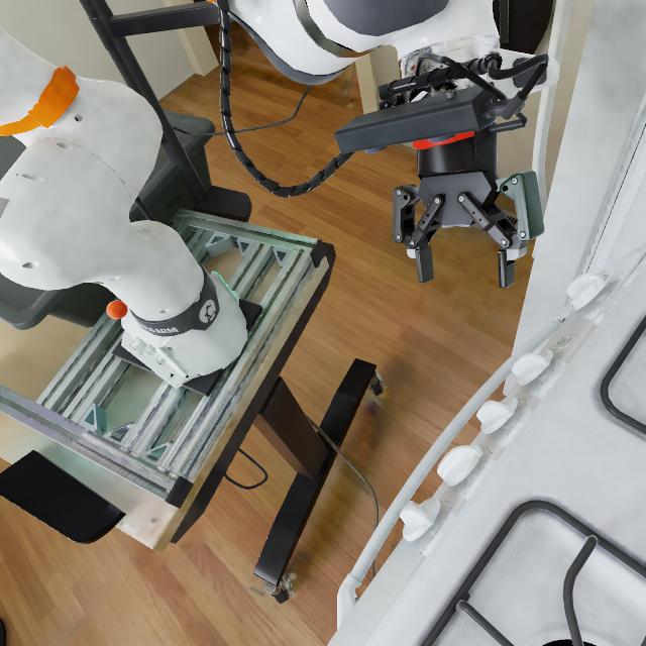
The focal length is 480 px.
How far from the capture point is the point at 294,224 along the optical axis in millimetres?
2015

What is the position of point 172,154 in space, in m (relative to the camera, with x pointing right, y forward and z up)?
(-0.287, 0.917, 0.320)

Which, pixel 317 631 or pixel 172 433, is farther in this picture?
pixel 317 631

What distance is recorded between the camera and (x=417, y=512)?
46.7cm

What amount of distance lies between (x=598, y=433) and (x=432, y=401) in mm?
1036

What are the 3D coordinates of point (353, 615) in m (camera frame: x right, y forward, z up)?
(0.031, 0.479, -0.291)

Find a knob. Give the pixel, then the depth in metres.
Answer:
[526,367], 0.542 metres

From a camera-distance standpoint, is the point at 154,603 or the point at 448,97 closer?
the point at 448,97

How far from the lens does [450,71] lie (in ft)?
1.175

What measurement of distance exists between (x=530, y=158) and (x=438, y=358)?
801 millimetres

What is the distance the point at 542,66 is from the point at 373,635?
0.431 meters

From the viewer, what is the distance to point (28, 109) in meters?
0.449

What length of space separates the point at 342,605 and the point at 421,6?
584 millimetres

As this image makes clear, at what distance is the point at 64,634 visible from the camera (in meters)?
1.335

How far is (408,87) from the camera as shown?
0.394 m

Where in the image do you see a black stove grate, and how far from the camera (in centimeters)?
[640, 329], 47.9 centimeters

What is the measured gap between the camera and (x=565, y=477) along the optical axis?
16.78 inches

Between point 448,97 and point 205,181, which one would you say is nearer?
point 448,97

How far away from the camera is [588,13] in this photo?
1249 millimetres
